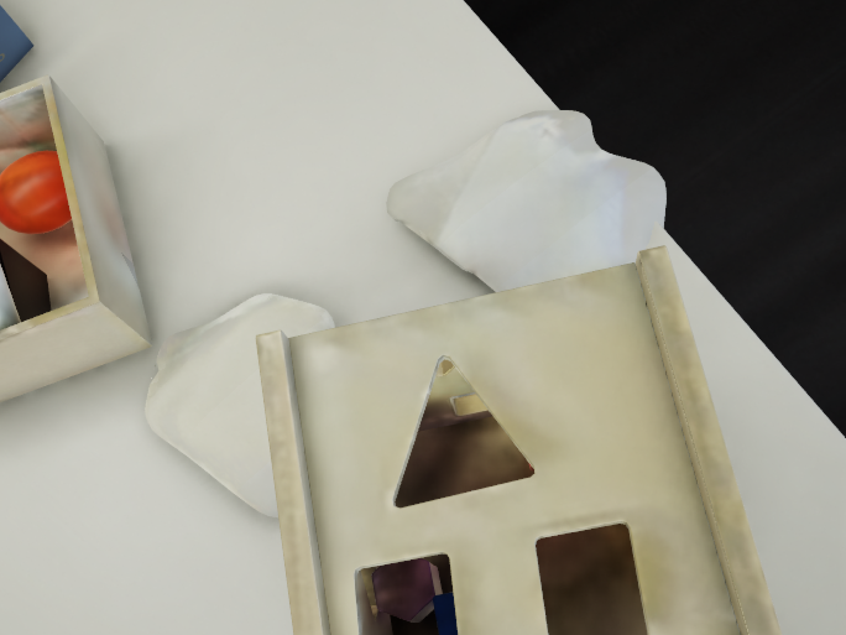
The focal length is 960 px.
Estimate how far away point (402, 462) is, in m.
0.298
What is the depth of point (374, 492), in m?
0.296
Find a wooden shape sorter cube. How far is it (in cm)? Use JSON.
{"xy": [689, 371], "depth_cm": 28.3}
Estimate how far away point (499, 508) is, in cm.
28.8
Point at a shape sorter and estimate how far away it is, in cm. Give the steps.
Position in the image: (584, 447)
Opposite edges: (319, 553), (694, 472)
Span in the image = √((694 - 319)² + (553 - 472)²) = 384 px
Actual span ≈ 11.5 cm
Distance from the camera = focal length × actual span / span in the image = 960 × 11.5 / 384 = 28.8 cm
